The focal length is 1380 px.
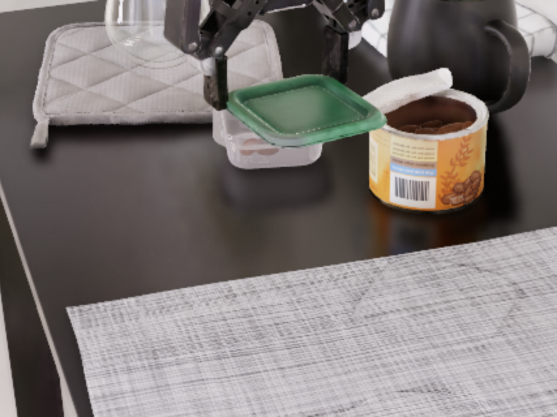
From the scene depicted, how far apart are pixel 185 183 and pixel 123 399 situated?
0.884 feet

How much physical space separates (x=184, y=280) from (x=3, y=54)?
43.5 cm

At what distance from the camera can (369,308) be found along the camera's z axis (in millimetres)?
877

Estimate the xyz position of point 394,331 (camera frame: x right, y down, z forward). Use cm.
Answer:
(7.2, 7.6, 85.2)

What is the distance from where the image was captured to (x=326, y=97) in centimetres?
91.4

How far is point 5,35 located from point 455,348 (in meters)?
0.634

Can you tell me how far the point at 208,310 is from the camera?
0.873m

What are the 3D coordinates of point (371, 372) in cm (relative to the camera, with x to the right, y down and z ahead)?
(5.5, 9.7, 81.5)

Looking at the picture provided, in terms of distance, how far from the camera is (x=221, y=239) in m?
0.957

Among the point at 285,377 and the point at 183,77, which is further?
the point at 183,77

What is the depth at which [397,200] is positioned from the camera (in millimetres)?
985

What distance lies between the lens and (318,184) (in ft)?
3.365

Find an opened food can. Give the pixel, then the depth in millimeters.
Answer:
[453, 186], 975 millimeters

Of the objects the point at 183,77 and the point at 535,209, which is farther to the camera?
the point at 183,77

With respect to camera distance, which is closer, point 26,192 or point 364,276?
point 364,276

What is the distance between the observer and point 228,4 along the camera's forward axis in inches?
35.10

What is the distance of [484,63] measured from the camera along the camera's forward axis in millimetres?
1070

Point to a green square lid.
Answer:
(309, 104)

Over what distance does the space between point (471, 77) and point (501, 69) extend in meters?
0.028
